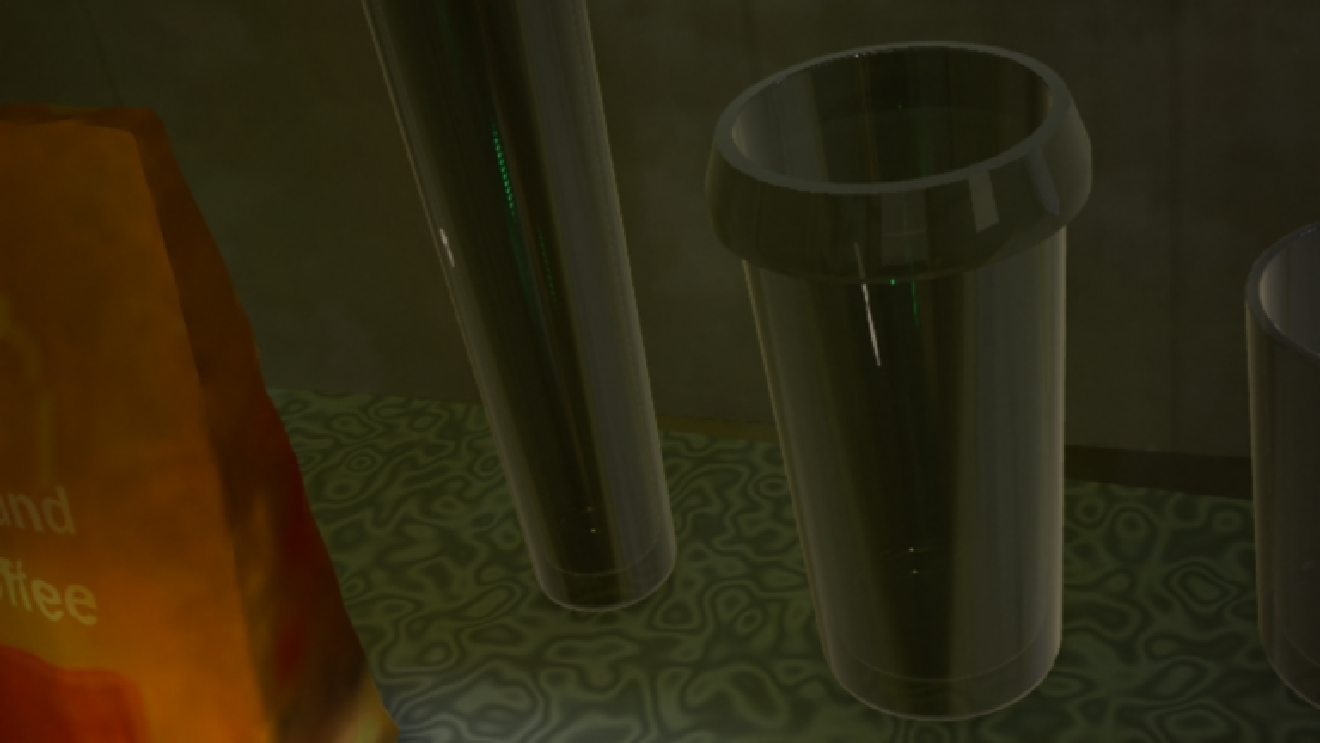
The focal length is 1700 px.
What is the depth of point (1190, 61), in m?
0.399
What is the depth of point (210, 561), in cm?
32.4
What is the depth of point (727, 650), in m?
0.422
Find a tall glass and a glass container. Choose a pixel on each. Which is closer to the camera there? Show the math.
Tall glass: pixel (533, 322), depth ≈ 39.0 cm
Glass container: pixel (894, 241), depth ≈ 31.0 cm
Compare the depths: 31.0 < 39.0
Closer to the camera: glass container
